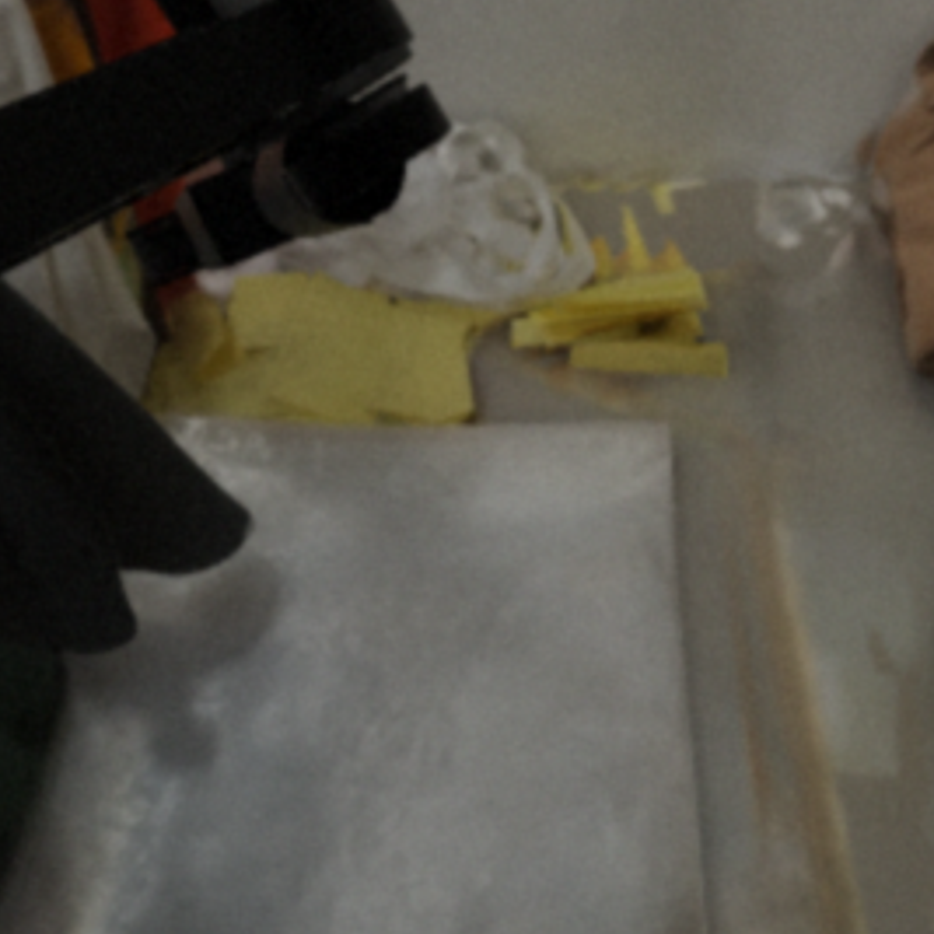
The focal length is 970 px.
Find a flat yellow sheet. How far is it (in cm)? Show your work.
Position in the image: (428, 386)
Opposite edges: (368, 356), (468, 383)
Span in pixels = √((468 - 368)² + (383 - 356)²) = 104 px
True span ≈ 7.3 cm
Distance = focal length · true span / span in pixels = 970 · 7.3 / 104 = 68.1 cm
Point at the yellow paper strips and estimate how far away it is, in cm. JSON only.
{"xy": [571, 323], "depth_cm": 67.8}
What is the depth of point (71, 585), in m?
0.398
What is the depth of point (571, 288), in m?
0.701
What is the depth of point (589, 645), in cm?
54.3
